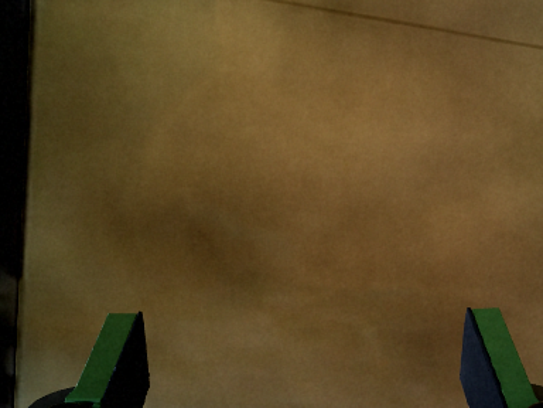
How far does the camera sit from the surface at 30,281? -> That's 46cm.
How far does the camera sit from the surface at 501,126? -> That's 53cm.
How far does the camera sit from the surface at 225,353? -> That's 53cm.
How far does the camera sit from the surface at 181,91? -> That's 45cm.
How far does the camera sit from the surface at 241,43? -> That's 45cm.
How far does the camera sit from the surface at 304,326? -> That's 55cm.
